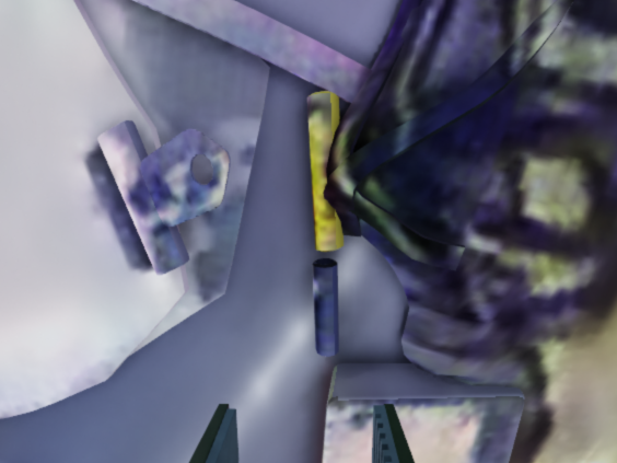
Query: Let me know the depth of point column 159, row 157. A rough figure will do.
Result: 13 centimeters.
Query: Determine the distance from the yellow marker pen at column 325, row 124 to point column 304, row 315. A rough figure will do.
Result: 10 centimeters.
Query: What depth does the camera see the long thin strip at column 278, row 43 at? A rough figure will do.
Result: 13 centimeters.
Query: From the camera, how far is the yellow marker pen at column 325, row 124? A rough figure will do.
Result: 13 centimeters.
Query: Find the depth of point column 345, row 30. A rough figure will do.
Result: 13 centimeters.
